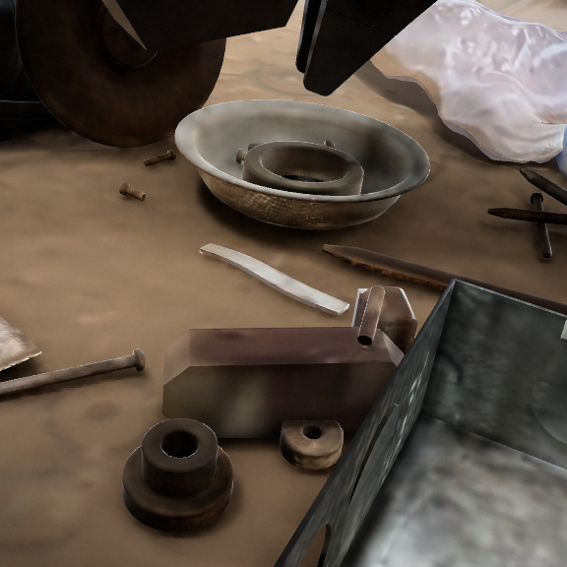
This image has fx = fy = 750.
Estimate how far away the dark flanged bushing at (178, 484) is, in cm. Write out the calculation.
Physical span ≈ 2.5 cm
Edges: (178, 418), (178, 531)
Span in the image = 531 - 418 = 113 px
Depth = focal length * physical span / span in the image = 750 * 2.5 / 113 = 16.6 cm
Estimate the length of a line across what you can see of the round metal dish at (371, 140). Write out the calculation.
Physical span ≈ 9.5 cm
Edges: (178, 150), (425, 180)
Span in the image = sqrt((425 - 178)^2 + (180 - 150)^2) = 249 px
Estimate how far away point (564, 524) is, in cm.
17.8
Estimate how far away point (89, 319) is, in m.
0.225
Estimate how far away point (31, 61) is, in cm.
29.2
